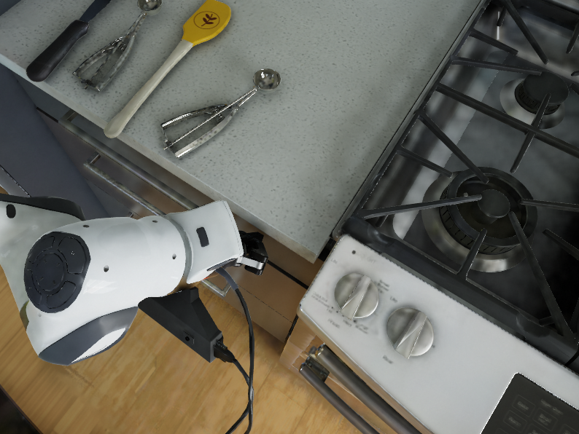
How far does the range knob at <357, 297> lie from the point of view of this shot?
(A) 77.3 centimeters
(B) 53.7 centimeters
(B)
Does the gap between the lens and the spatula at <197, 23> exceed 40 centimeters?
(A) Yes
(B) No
(A)
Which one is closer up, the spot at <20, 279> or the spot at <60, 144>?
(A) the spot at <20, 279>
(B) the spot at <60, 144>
(A)
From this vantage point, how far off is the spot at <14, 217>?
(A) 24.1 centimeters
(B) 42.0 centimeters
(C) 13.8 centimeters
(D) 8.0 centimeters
(B)
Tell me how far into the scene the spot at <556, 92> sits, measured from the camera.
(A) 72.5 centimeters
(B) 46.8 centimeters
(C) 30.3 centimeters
(A)
